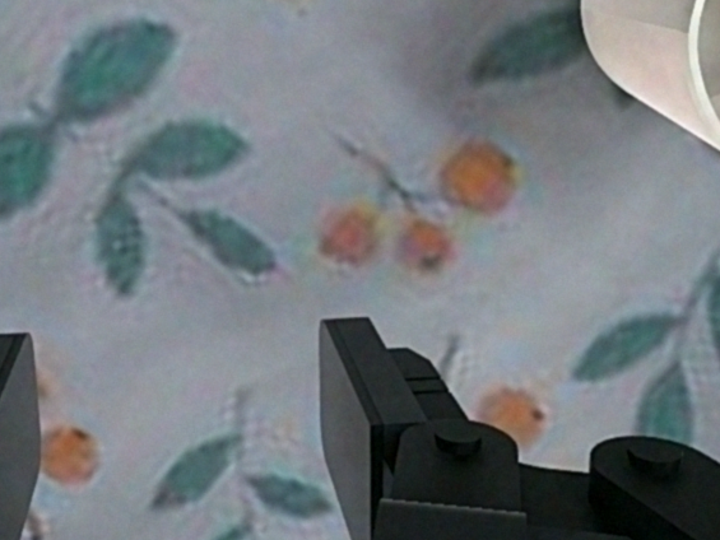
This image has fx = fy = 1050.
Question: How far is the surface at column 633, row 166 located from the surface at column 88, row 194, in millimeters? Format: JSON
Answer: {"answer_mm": 157}

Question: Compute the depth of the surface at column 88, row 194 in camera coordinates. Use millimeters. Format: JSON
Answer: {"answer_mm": 285}

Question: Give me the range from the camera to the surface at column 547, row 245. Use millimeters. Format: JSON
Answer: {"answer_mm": 318}

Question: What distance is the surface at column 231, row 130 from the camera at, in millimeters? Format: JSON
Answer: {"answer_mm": 288}

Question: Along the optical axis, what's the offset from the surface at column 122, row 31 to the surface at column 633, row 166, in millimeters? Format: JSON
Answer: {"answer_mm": 42}

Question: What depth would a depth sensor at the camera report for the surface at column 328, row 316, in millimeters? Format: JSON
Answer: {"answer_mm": 311}

